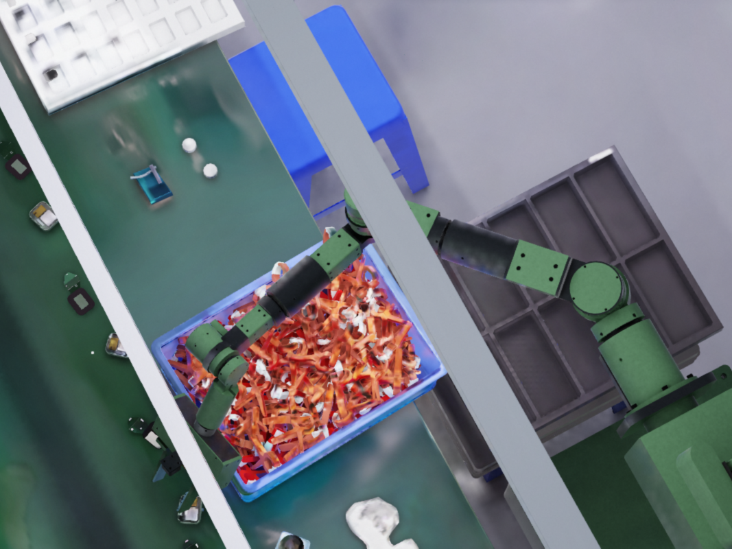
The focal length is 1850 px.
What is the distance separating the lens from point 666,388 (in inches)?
111.10

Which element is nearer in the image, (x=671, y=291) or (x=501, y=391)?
(x=501, y=391)

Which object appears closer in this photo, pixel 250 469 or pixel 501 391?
pixel 501 391

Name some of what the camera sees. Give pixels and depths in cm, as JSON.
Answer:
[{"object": "white cloth", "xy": [378, 520], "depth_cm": 318.7}]

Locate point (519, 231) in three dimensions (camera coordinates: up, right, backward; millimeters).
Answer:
(81, 292, -3510)

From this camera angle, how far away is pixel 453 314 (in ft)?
6.769

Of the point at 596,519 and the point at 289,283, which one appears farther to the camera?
the point at 596,519

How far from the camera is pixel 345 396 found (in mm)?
3147

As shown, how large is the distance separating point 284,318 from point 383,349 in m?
0.270

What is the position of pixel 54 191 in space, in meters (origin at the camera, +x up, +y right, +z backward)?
(0.127, -0.477, -2.835)

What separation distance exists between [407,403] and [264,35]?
1229mm

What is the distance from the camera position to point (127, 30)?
11.162 ft

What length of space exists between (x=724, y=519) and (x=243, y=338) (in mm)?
807

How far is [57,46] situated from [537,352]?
105.1 centimetres

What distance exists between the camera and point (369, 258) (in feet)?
10.529

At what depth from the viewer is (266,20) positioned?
215.0 cm

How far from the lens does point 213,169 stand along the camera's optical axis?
3.349 m

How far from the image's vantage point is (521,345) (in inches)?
136.10
